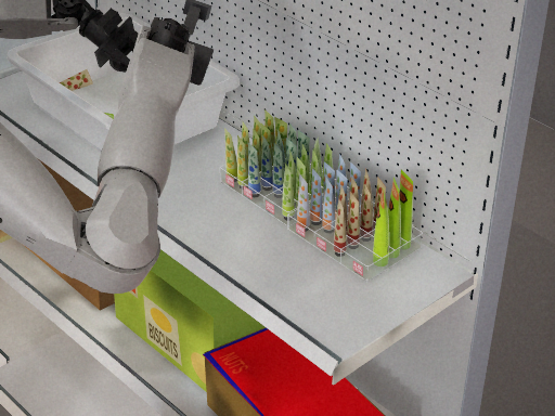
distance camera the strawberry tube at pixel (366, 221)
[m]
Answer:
roughly 2.26 metres
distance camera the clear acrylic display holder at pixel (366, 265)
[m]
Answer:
roughly 2.19 metres
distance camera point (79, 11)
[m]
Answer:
roughly 2.43 metres
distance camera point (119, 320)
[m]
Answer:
roughly 2.78 metres
